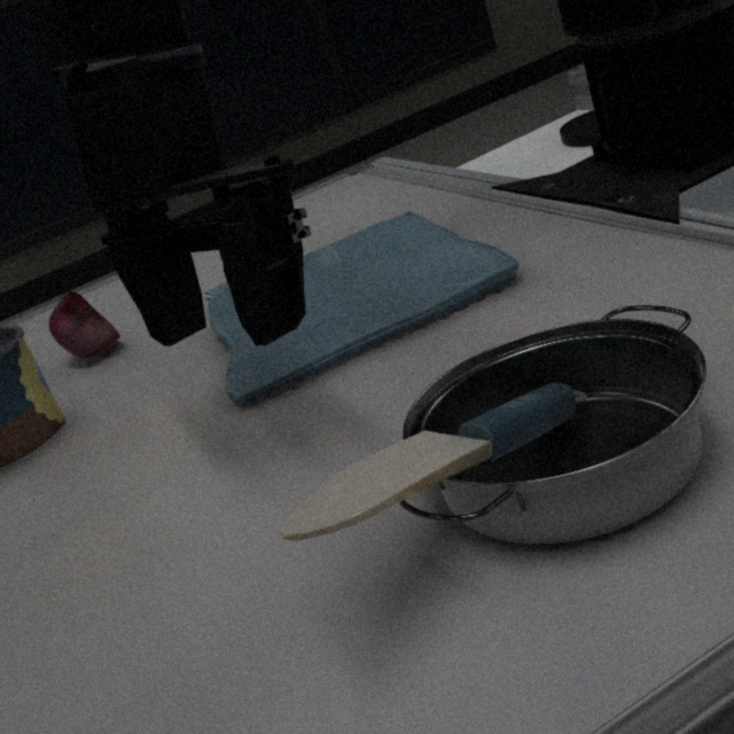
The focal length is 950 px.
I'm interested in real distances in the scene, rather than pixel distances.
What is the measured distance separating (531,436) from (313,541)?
8.5 centimetres

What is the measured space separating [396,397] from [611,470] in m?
0.152

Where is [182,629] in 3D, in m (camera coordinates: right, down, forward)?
(-0.061, 0.086, 0.313)

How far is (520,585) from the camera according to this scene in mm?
279

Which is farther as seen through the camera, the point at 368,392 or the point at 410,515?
the point at 368,392

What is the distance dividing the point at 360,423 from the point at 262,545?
7.9 cm

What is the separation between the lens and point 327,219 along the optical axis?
70.5cm

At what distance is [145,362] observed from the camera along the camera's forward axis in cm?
55.5

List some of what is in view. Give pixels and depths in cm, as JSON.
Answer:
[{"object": "light blue folded cloth", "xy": [382, 288], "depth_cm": 50.9}, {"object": "blue handled utensil", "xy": [364, 500], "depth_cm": 25.9}]

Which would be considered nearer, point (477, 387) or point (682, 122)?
point (477, 387)

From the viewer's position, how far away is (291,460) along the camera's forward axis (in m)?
0.392

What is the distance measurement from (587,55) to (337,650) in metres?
0.418

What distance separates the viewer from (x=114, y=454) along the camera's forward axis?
1.491 ft

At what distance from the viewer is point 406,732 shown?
243mm

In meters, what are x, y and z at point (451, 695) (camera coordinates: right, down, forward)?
(0.022, 0.086, 0.249)

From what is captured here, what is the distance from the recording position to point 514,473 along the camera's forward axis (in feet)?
1.075

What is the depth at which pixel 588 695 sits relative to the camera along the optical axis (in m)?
0.235

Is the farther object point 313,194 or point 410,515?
point 313,194
